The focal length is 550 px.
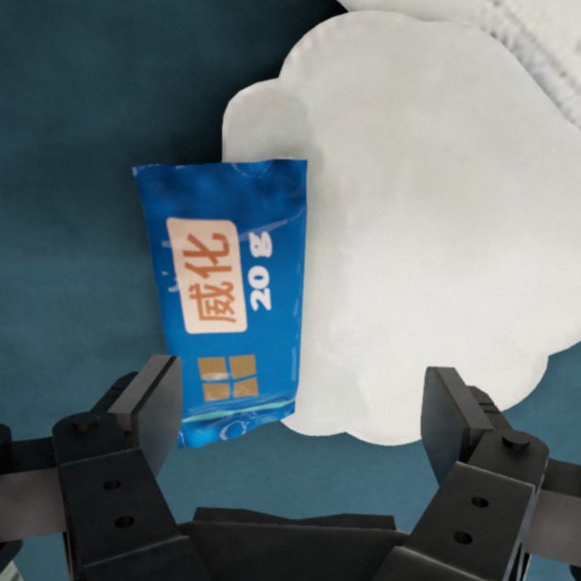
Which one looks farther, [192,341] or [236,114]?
[192,341]

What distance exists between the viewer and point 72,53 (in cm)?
19.4

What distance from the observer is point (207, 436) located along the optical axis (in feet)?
0.741

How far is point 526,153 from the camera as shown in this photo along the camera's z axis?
0.181 metres

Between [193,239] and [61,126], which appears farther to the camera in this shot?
[61,126]

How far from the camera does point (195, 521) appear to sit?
8.3 centimetres

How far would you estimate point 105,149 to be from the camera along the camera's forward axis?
0.686 ft

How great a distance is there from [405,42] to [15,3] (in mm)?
130

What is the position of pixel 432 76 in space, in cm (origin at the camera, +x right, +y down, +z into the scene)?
(4.4, -6.6, 17.0)

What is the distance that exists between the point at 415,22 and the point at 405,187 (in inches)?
2.07

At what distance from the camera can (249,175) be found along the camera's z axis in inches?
7.31

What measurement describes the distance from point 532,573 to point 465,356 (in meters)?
0.172

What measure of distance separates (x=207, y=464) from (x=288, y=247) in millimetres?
146

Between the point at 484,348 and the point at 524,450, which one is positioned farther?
the point at 484,348

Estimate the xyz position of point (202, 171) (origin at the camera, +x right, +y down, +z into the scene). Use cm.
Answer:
(-2.9, -3.9, 18.3)

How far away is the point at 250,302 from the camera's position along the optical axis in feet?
0.640

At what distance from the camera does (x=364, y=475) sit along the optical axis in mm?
281

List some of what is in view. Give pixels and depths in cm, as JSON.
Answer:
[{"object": "blue snack pack", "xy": [240, 375], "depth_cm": 20.7}]
